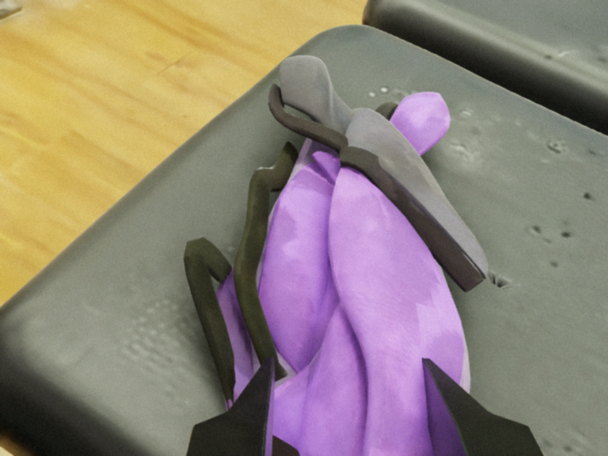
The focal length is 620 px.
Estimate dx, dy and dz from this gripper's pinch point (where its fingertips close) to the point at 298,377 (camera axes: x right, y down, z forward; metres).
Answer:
(-0.011, 0.006, 0.012)

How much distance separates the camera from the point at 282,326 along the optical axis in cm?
15.6

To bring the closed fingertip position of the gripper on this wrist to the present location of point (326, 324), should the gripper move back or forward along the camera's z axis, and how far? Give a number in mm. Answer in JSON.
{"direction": "forward", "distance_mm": 19}

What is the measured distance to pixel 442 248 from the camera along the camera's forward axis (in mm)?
165

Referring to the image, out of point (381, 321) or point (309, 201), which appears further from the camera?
point (309, 201)

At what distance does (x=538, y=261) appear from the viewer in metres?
0.194

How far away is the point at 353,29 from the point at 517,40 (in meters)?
0.076

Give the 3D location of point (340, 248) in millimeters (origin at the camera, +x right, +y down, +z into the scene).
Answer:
(9, 5, 156)

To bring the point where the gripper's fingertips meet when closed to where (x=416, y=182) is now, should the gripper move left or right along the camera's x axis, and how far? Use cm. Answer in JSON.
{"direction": "right", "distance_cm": 2.2}

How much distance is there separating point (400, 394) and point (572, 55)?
207 millimetres

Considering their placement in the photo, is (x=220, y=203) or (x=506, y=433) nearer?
(x=506, y=433)

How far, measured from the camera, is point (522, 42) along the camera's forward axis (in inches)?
10.97

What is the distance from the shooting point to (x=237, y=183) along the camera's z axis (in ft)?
0.668

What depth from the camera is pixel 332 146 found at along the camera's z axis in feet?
0.594

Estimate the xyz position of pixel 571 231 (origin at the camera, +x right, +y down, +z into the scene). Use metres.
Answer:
(0.088, 0.001, 0.204)

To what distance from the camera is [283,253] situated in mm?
162

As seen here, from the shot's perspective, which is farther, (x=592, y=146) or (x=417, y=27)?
(x=417, y=27)

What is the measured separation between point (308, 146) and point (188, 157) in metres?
0.043

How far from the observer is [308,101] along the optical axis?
18.5 centimetres

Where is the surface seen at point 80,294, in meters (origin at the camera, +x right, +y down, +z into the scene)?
(-0.062, 0.018, 0.171)

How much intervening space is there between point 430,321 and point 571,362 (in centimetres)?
5.5

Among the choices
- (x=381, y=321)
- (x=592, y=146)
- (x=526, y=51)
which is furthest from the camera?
(x=526, y=51)

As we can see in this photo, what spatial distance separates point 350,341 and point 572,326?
0.244 feet

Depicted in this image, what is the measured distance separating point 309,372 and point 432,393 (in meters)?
0.038

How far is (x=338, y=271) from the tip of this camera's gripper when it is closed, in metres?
0.024

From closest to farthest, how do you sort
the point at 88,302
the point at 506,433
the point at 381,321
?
1. the point at 506,433
2. the point at 381,321
3. the point at 88,302

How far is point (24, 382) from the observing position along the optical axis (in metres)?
0.155
